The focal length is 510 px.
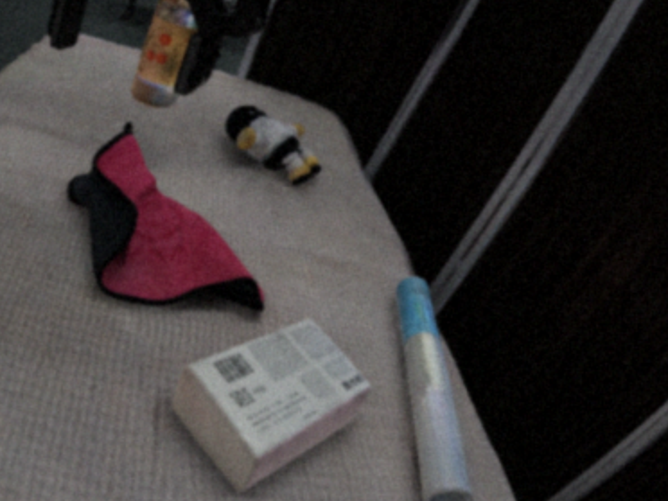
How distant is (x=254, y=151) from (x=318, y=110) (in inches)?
18.13

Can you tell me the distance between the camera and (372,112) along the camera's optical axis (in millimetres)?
1310

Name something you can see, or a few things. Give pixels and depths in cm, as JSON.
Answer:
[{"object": "crumpled pink towel", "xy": [144, 263], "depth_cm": 48.4}, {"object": "tissue pack", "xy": [239, 395], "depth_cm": 34.8}]

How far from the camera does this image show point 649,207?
0.698 metres

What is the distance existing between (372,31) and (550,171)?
60.1cm

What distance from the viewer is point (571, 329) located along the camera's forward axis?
78.9 cm

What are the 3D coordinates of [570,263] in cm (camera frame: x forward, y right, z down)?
(81.0, 40.6, 1.2)

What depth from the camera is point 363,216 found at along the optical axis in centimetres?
81.6

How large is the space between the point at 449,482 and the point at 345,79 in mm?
1088

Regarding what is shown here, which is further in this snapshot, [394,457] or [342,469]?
[394,457]

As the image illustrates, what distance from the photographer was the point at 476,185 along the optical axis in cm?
100.9

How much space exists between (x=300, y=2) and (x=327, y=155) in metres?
0.493

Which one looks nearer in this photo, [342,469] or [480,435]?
[342,469]

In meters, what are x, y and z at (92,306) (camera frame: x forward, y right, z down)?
(0.426, -0.221, 0.047)

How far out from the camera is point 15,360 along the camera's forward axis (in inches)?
13.49

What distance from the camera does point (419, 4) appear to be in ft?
3.792

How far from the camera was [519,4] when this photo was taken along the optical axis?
0.979 meters

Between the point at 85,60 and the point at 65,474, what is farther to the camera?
the point at 85,60
